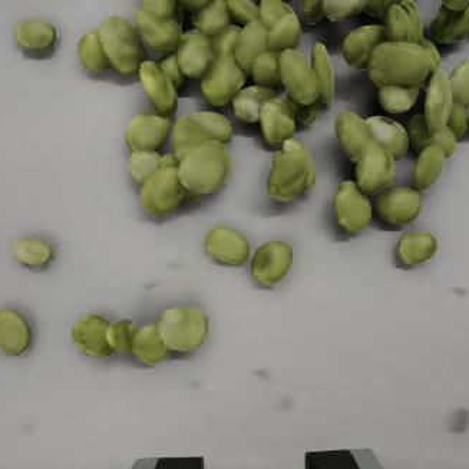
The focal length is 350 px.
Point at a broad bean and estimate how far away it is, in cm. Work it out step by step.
Position in the image: (22, 30)
Opposite edges: (14, 35), (55, 35)
Apparent size = 55 - 14 = 41 px
Physical size ≈ 1.9 cm
Depth = focal length * physical size / apparent size = 350 * 1.9 / 41 = 16.2 cm
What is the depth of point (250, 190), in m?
0.172
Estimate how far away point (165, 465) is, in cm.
7.4
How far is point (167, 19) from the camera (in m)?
0.159
